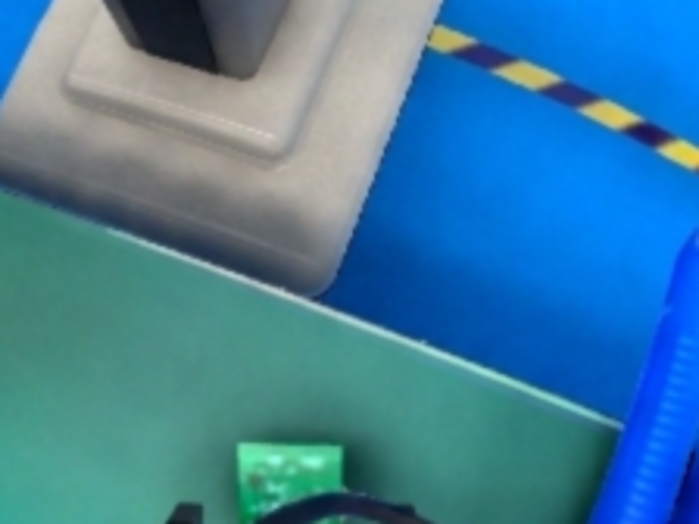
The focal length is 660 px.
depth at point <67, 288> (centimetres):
23.6
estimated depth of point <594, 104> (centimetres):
113.7
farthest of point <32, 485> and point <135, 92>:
point <135, 92>
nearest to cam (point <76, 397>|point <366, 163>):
point <76, 397>
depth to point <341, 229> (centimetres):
76.8
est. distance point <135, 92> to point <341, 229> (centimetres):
28.9
